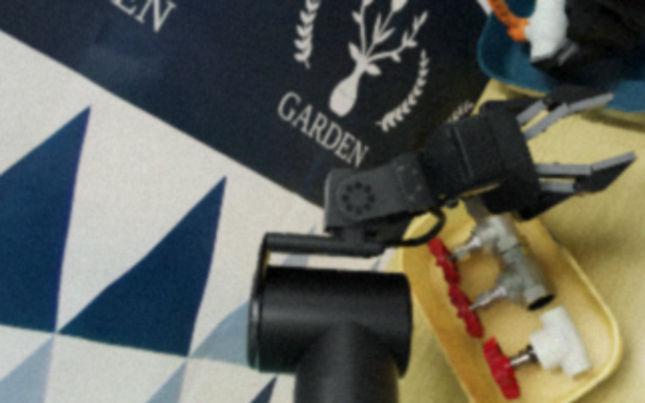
(1) I'm wondering how far the white plastic ball valve at (535, 27) is from the white plastic stop valve at (567, 341). Roughly is fine. Reply in plain English.
Solution: The distance of the white plastic stop valve at (567, 341) from the white plastic ball valve at (535, 27) is about 0.34 meters.
(2) How far is the white plastic ball valve at (535, 27) from where the picture was taken? Roughly is fine. Reply in plain English.
Solution: The white plastic ball valve at (535, 27) lies at roughly 0.78 meters from the camera.
(3) depth check: the white plastic stop valve at (567, 341) beyond the point at (297, 279)? True or false?
Solution: True
(4) Work out how much farther the steel stop valve at (505, 233) lies from the camera than the point at (389, 187) does. Roughly is fine. Reply in plain English.
Solution: The distance from the camera to the steel stop valve at (505, 233) exceeds that to the point at (389, 187) by 0.27 meters.
(5) Please tell me the depth of the point at (531, 349) as seen from the camera. Roughly is fine. Reply in plain English.
Solution: The point at (531, 349) has a depth from the camera of 0.73 meters.
